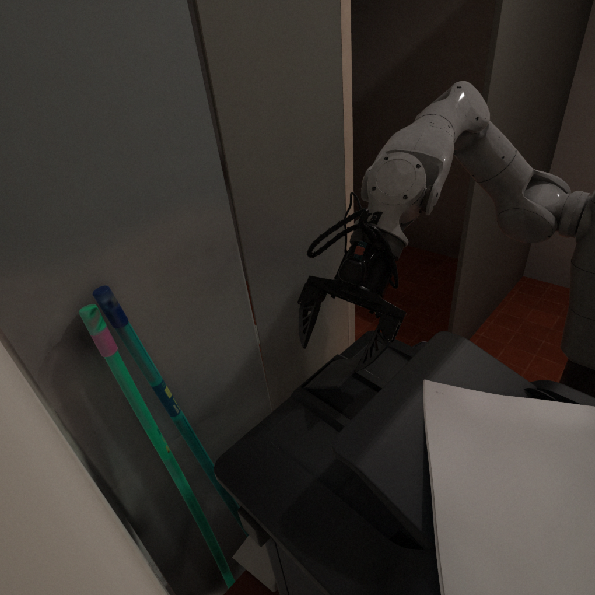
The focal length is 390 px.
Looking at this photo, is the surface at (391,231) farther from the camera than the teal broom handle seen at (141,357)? Nope
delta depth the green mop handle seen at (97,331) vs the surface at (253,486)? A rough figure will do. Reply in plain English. Estimated 4in.
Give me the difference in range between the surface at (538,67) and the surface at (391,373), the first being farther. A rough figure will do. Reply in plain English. By about 44in.
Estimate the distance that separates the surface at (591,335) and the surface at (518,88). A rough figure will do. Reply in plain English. The distance is about 51in.
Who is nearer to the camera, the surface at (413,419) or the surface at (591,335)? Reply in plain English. The surface at (413,419), I think.
